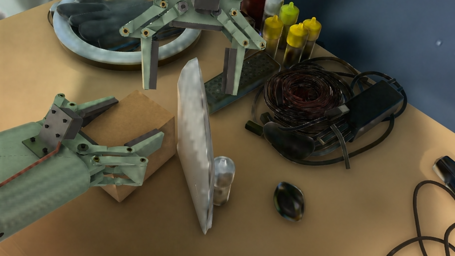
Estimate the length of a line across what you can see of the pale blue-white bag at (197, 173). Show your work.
Actual size ≈ 19.7 cm
Edge pixels: (185, 65), (204, 234)
Size in pixels = √((204 - 185)² + (234 - 65)²) = 170 px
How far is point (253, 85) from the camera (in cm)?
62.0
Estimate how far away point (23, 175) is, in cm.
33.9
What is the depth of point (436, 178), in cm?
55.6
